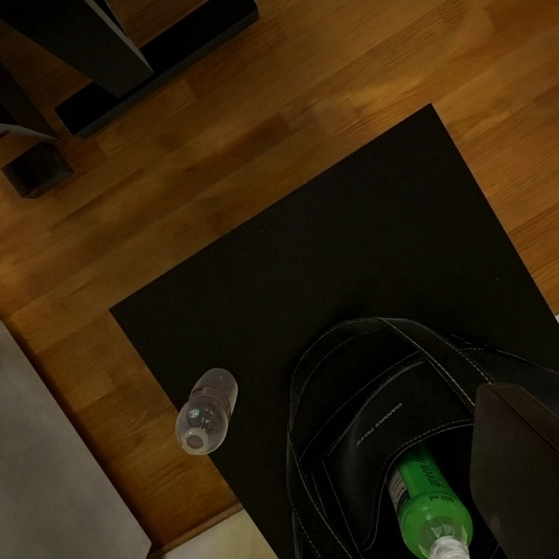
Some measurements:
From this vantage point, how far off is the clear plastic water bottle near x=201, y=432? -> 56.5 cm
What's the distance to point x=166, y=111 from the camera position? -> 113.4 cm
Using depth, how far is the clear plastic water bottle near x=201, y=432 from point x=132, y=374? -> 70.4 cm
